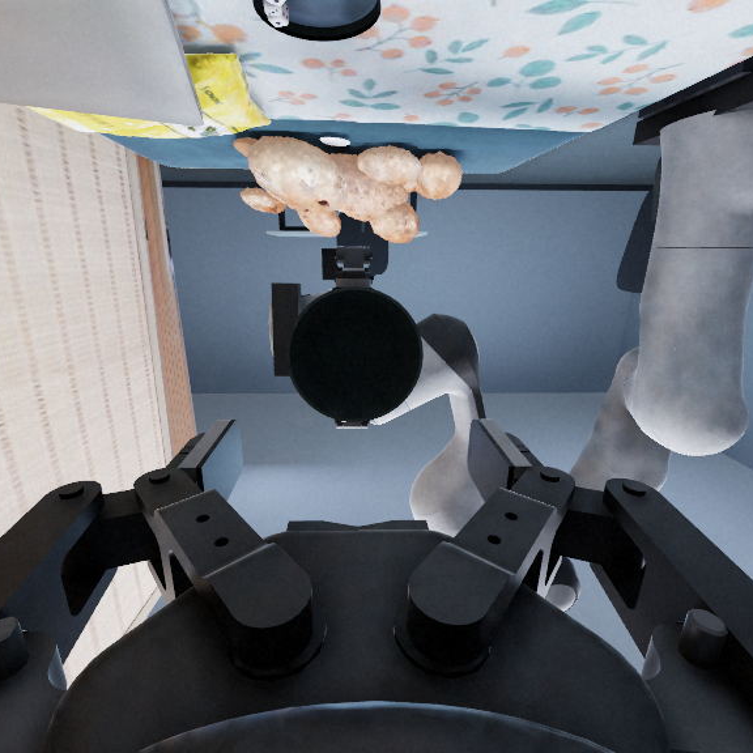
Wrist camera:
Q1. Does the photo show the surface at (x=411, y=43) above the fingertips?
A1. Yes.

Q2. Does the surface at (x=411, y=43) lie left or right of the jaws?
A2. Right.

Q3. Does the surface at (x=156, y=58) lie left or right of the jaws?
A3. Left.

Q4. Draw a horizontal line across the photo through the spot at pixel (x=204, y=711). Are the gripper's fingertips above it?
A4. Yes.

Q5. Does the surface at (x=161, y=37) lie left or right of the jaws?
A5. Left.

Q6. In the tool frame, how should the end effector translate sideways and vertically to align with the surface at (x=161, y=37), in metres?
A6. Left by 0.114 metres, then up by 0.191 metres.

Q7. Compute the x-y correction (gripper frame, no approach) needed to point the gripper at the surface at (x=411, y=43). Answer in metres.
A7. Right by 0.049 metres, then up by 0.237 metres.

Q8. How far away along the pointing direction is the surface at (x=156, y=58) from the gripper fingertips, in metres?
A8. 0.175 metres.

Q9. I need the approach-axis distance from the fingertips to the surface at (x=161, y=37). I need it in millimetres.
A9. 147 millimetres.

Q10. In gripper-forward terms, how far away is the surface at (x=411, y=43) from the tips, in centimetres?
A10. 26.0 centimetres.

